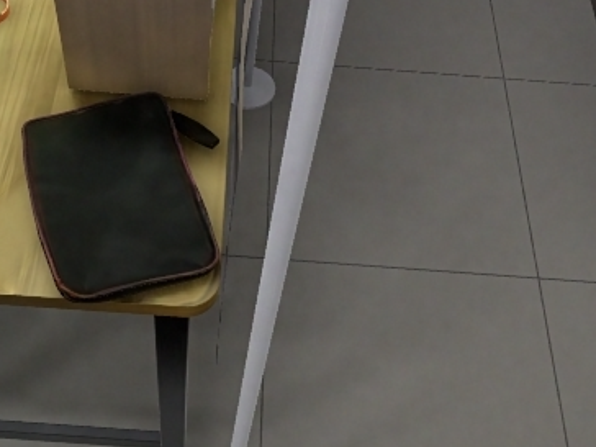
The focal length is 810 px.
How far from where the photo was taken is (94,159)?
910 millimetres

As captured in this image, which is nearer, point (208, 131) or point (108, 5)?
point (108, 5)

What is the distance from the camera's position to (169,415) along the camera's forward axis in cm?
118.8

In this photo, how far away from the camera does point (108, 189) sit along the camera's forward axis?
892 mm

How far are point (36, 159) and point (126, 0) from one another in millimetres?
203

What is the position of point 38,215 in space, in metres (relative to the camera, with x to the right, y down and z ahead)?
(-0.284, -0.009, 0.855)

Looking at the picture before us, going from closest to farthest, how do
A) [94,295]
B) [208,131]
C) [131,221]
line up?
[94,295], [131,221], [208,131]

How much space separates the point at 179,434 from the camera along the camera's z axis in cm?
125.9

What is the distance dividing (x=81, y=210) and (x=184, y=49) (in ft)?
0.743

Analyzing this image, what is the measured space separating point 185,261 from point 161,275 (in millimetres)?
33

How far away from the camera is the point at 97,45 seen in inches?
36.78

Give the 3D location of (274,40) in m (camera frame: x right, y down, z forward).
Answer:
(-0.070, -0.481, 2.150)

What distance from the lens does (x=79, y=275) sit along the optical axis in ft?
2.711

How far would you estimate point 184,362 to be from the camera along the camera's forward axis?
1032mm

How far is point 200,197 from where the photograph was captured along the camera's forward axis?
0.909 meters

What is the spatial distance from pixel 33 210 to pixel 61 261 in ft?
0.228
